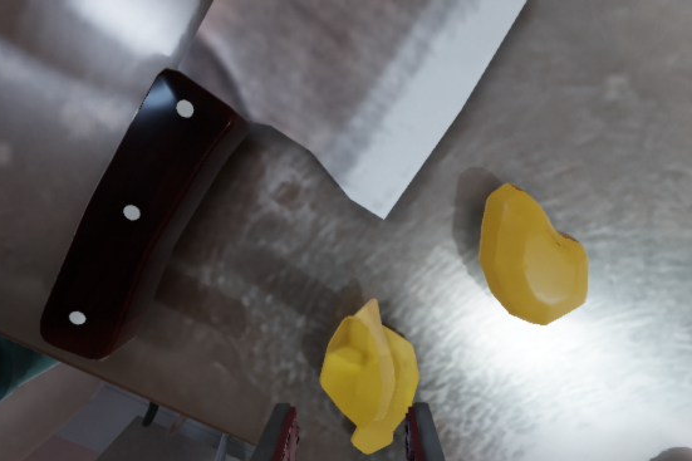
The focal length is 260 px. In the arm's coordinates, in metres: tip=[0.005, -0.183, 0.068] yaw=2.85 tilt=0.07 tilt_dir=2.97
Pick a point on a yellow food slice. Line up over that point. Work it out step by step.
Yellow food slice: pixel (358, 390)
Spot straight below the gripper: (352, 377)
Error right in the image ≈ 0.002 m
Error up in the image ≈ -0.008 m
Image right, in the arm's axes = (cos(yaw), sin(yaw)) = (cos(2.85), sin(2.85)) = (-0.958, 0.287)
Image up, in the arm's axes = (-sin(yaw), cos(yaw)) = (-0.287, -0.958)
Move = error right * image right + error up * image up = 0.002 * (-0.958, 0.287) + (-0.008) * (-0.287, -0.958) = (0.000, 0.008) m
Target = tip + move = (0.005, -0.183) + (0.000, 0.008) = (0.005, -0.175) m
Length of the move = sqrt(0.000^2 + 0.008^2) = 0.008 m
Lined up before the move (within 0.02 m)? 0.008 < 0.02, so yes
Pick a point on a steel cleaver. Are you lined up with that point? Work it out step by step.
Steel cleaver: pixel (423, 68)
Spot straight below the gripper: (352, 377)
Error right in the image ≈ 0.029 m
Error up in the image ≈ 0.126 m
Image right, in the arm's axes = (cos(yaw), sin(yaw)) = (cos(2.85), sin(2.85)) = (-0.958, 0.287)
Image up, in the arm's axes = (-sin(yaw), cos(yaw)) = (-0.287, -0.958)
Move = error right * image right + error up * image up = 0.029 * (-0.958, 0.287) + 0.126 * (-0.287, -0.958) = (-0.064, -0.112) m
Target = tip + move = (0.005, -0.183) + (-0.064, -0.112) = (-0.059, -0.295) m
Length of the move = sqrt((-0.064)^2 + (-0.112)^2) = 0.129 m
Lined up (within 0.02 m)? 0.129 >= 0.02, so no
